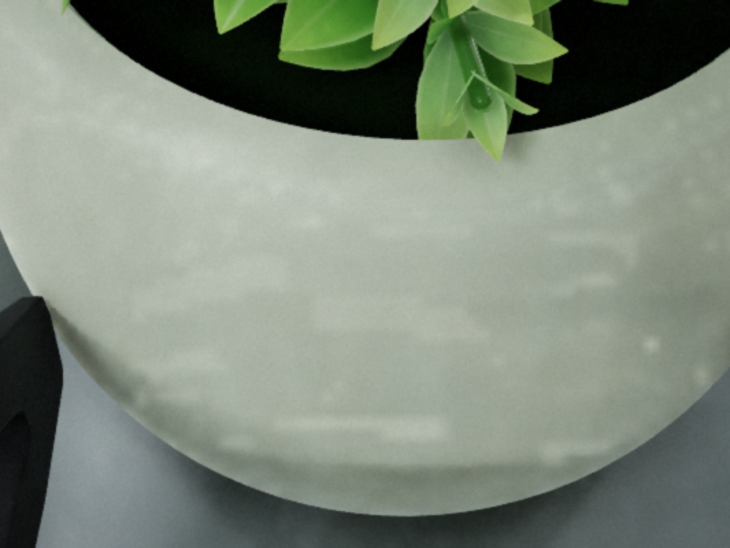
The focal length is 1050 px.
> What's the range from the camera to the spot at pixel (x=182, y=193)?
Around 9cm.
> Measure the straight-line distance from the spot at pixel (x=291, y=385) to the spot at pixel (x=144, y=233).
Best guess: 2cm.
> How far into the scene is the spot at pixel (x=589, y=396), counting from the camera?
About 11cm.
